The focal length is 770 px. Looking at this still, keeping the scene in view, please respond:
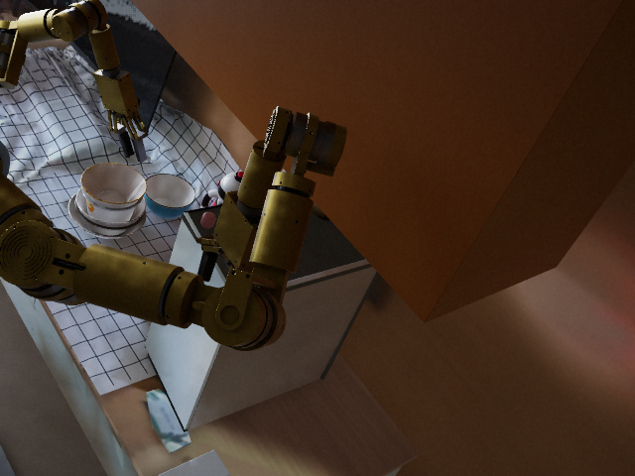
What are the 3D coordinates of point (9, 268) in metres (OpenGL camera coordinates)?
(-0.425, -0.042, -1.057)

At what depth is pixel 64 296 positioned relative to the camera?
1.118 meters

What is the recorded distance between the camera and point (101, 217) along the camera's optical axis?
185.0 centimetres

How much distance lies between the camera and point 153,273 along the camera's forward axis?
3.272ft

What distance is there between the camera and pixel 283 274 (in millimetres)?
1051

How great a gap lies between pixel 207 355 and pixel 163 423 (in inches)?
9.82

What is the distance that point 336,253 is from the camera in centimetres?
148.4

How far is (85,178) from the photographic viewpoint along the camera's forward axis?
184.8cm

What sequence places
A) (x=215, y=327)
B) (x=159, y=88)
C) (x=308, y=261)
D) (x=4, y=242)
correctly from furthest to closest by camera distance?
1. (x=159, y=88)
2. (x=308, y=261)
3. (x=4, y=242)
4. (x=215, y=327)

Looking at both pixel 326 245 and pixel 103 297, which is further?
pixel 326 245

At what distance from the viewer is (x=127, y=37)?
2.124m

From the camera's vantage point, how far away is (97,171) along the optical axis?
74.16 inches

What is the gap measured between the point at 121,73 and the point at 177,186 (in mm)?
385

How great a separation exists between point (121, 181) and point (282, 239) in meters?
0.991

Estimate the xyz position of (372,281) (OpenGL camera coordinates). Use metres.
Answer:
(0.112, -0.088, -1.555)

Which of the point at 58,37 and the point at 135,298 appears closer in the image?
the point at 135,298

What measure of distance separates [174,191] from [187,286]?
1.114 meters
